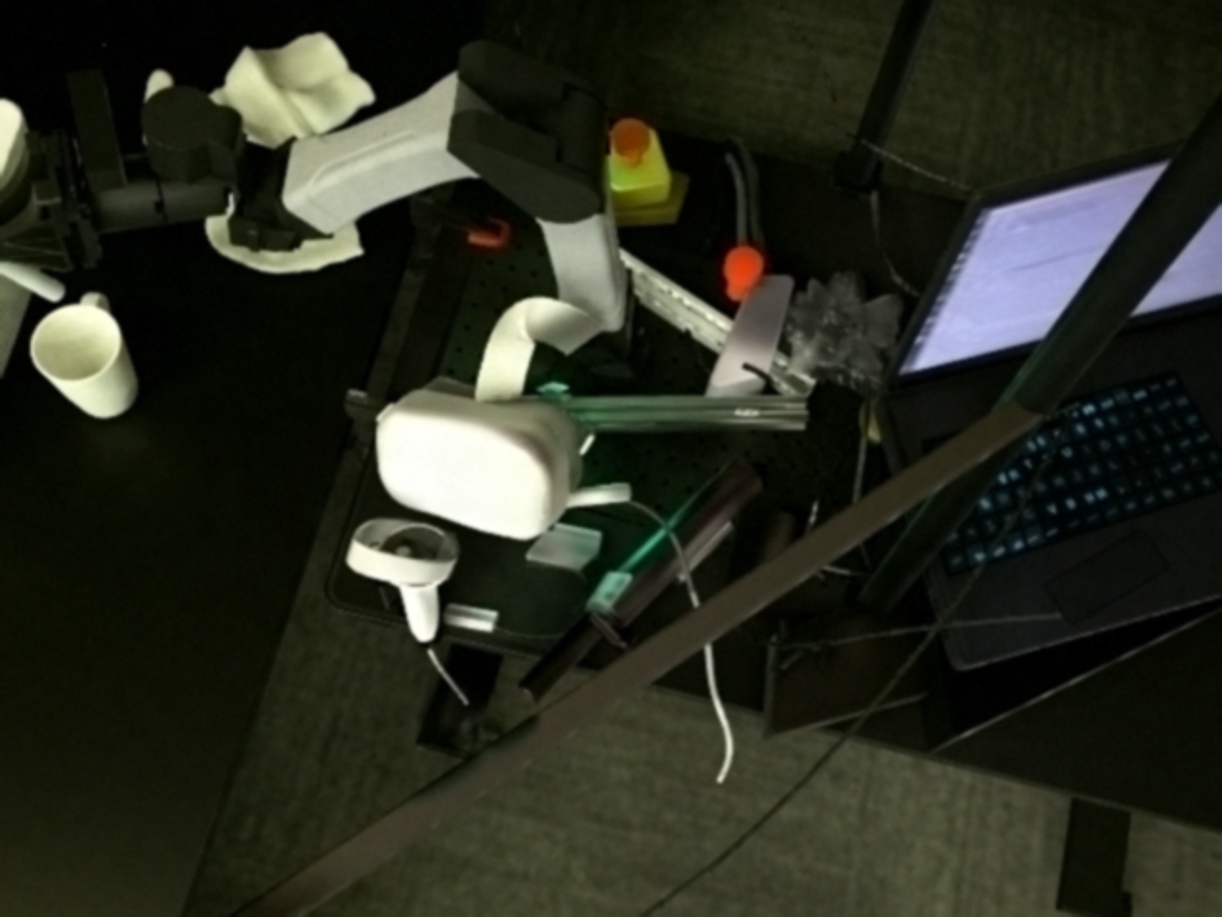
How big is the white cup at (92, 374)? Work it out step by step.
True span ≈ 12.2 cm
Opposite edges: (59, 308), (113, 416)
Span in pixels = √((113 - 59)² + (416 - 308)²) = 121 px
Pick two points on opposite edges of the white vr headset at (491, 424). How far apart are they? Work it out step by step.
True span ≈ 16.3 cm
Opposite edges: (376, 444), (568, 411)
Span in pixels = √((568 - 376)² + (444 - 411)²) = 195 px
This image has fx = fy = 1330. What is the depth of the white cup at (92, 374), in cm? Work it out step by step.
Distance from the camera = focal length × true span / span in pixels = 1330 × 12.2 / 121 = 134.1 cm
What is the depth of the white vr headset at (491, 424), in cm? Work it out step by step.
Distance from the camera = focal length × true span / span in pixels = 1330 × 16.3 / 195 = 111.2 cm
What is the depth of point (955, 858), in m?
1.942
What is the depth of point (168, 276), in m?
1.398
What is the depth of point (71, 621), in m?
1.256
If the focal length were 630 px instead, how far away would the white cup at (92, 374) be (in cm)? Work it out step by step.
Distance from the camera = focal length × true span / span in pixels = 630 × 12.2 / 121 = 63.5 cm
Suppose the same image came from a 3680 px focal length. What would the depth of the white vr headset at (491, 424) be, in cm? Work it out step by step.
Distance from the camera = focal length × true span / span in pixels = 3680 × 16.3 / 195 = 307.6 cm
